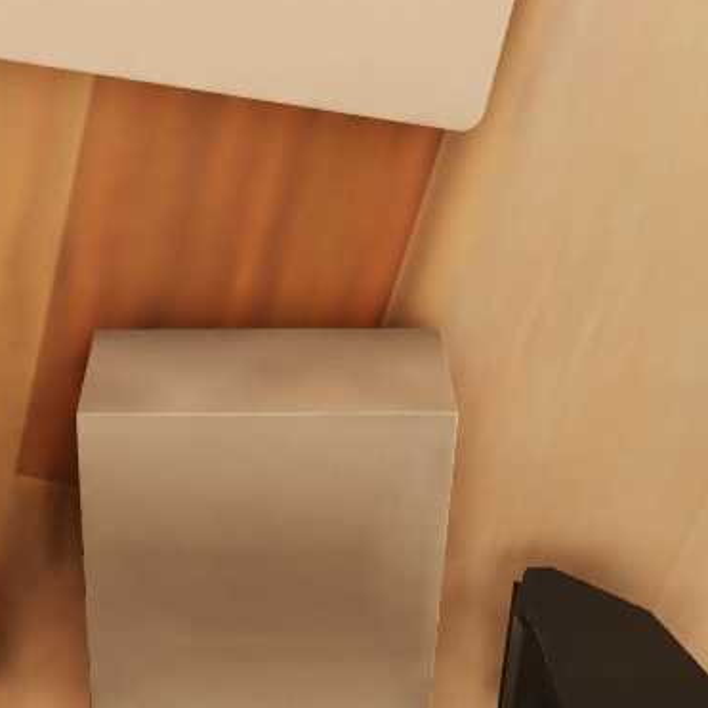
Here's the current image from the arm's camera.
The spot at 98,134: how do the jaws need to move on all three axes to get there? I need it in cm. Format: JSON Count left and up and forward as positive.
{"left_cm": 1.2, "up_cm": 4.7, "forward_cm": 0.8}
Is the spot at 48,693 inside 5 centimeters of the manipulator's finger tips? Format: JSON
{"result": true}
